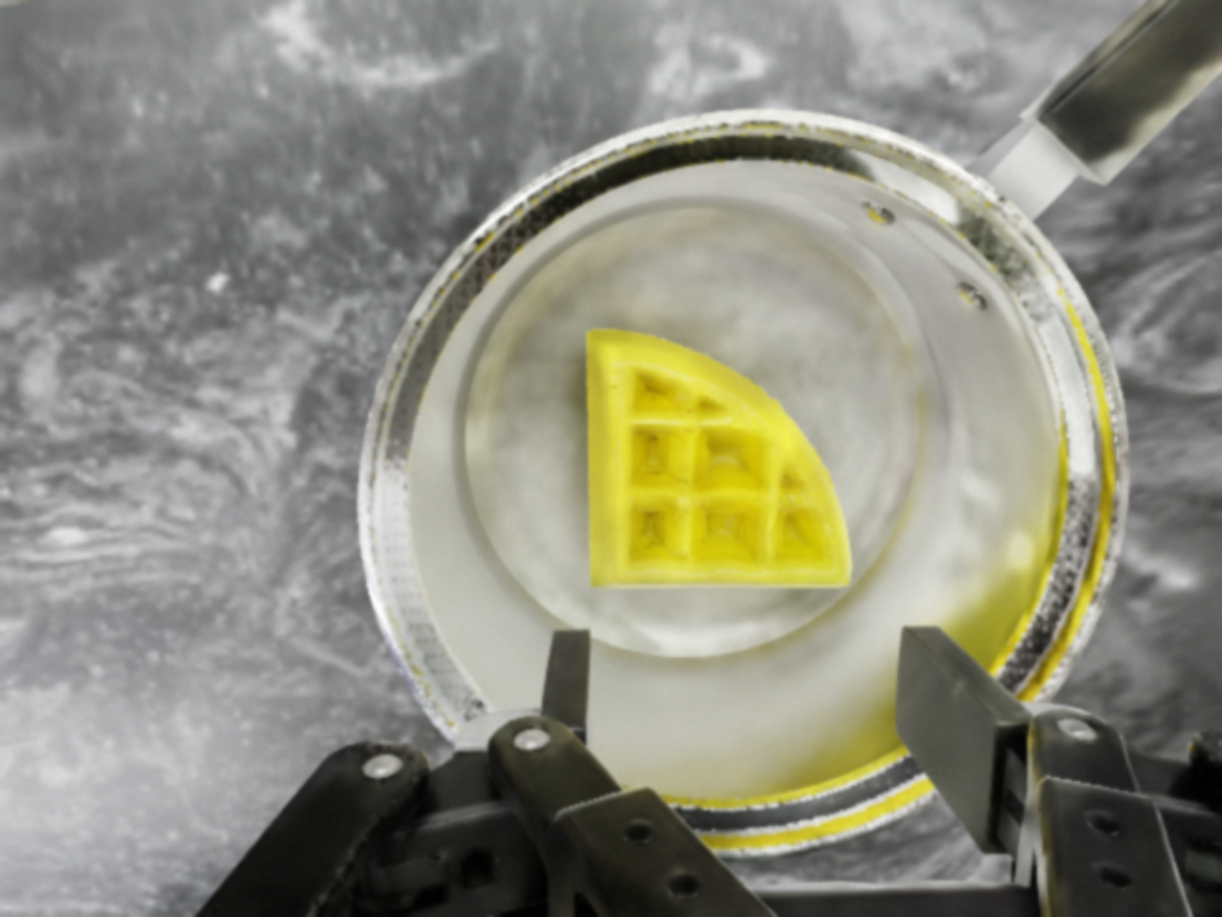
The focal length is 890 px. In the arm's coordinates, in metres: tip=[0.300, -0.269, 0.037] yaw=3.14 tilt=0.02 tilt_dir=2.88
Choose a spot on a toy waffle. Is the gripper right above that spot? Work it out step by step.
Toy waffle: at (663, 434)
Spot straight below the gripper: (676, 521)
Offset right in the picture ≈ -0.003 m
Offset up in the picture ≈ 0.026 m
Picture right, in the arm's axes = (cos(yaw), sin(yaw)) = (cos(3.14), sin(3.14)) = (-1.000, 0.002)
Picture up, in the arm's axes = (-sin(yaw), cos(yaw)) = (-0.002, -1.000)
Move = offset right * picture right + offset up * picture up = -0.003 * (-1.000, 0.002) + 0.026 * (-0.002, -1.000) = (0.003, -0.026) m
Goal = tip + move = (0.300, -0.269) + (0.003, -0.026) = (0.303, -0.295) m
Length of the move = sqrt(0.003^2 + (-0.026)^2) = 0.026 m
Lined up (within 0.02 m)? 0.026 >= 0.02, so no
